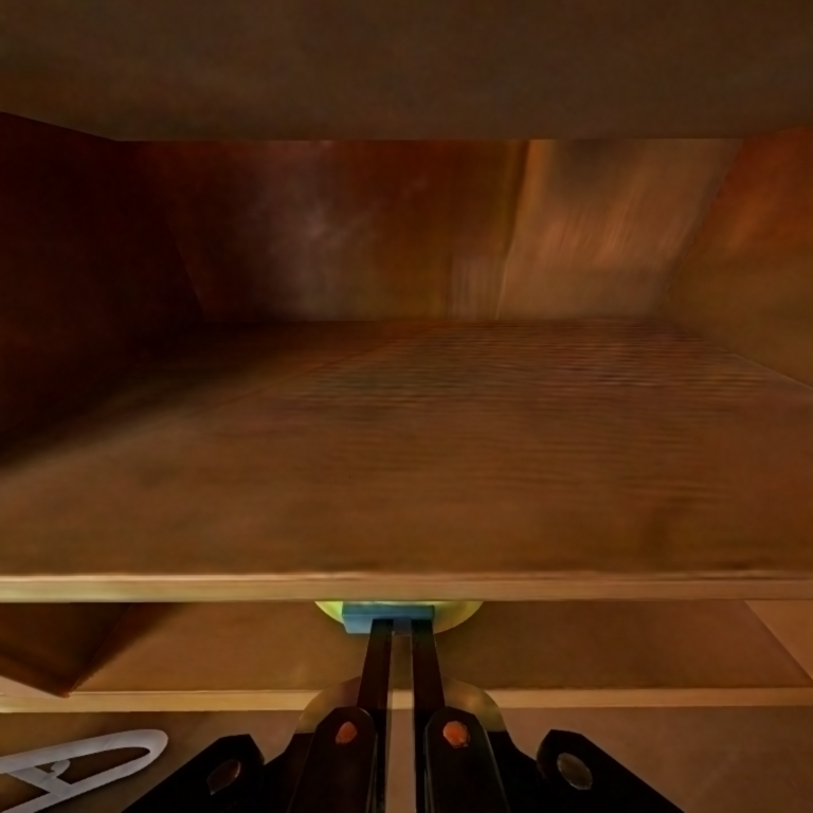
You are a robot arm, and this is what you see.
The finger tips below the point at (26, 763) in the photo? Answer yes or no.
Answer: no
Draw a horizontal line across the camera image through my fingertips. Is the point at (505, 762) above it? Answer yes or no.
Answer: no
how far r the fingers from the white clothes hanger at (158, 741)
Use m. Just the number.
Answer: 0.21
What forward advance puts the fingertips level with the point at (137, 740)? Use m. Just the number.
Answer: 0.09
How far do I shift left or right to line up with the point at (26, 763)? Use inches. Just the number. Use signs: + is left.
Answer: 8
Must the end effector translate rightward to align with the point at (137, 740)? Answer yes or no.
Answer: no
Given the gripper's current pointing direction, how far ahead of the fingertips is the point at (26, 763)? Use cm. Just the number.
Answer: 6
